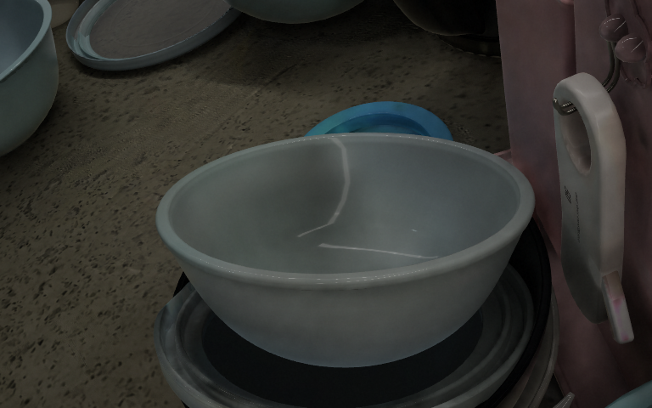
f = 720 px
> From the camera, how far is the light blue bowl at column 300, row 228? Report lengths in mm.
357
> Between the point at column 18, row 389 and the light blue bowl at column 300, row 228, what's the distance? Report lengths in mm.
205
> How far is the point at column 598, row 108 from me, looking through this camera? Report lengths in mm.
209
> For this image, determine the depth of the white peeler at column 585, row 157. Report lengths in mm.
236
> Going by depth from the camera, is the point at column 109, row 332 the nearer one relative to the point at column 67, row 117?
Yes
